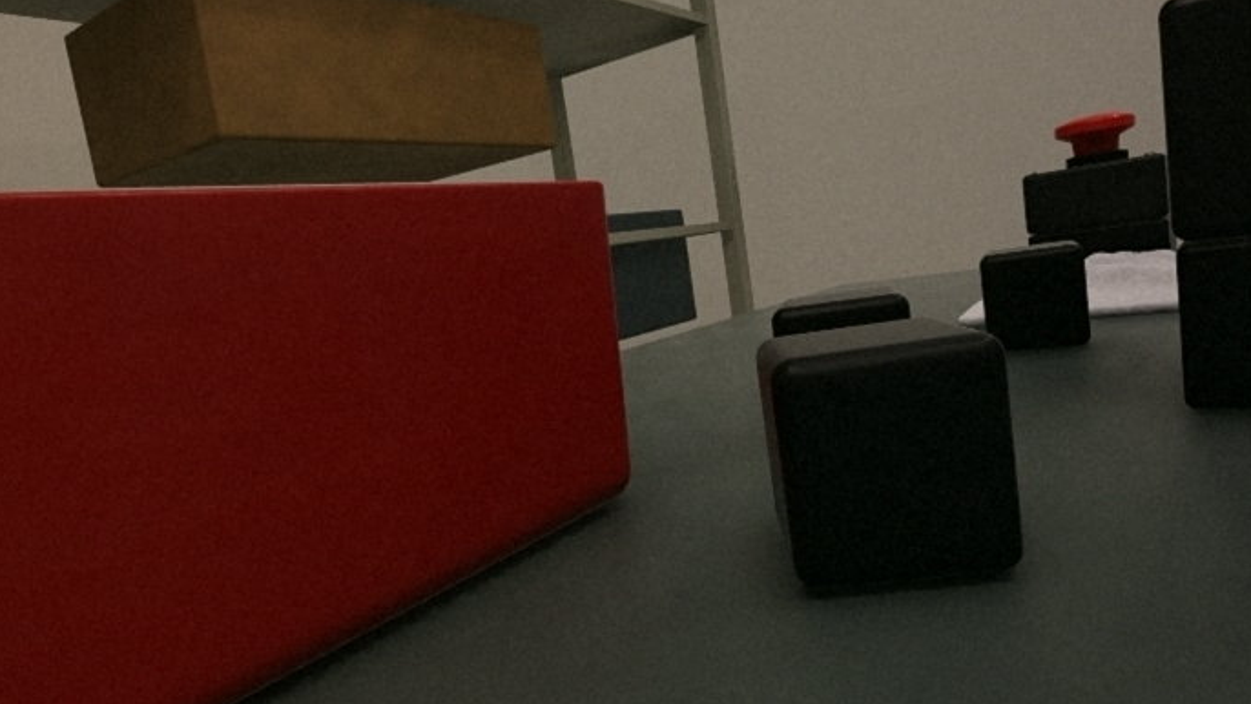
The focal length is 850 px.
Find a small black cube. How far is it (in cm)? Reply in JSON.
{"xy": [903, 504], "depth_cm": 10.3}
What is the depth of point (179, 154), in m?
1.007
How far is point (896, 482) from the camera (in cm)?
10.3
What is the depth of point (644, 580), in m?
0.123
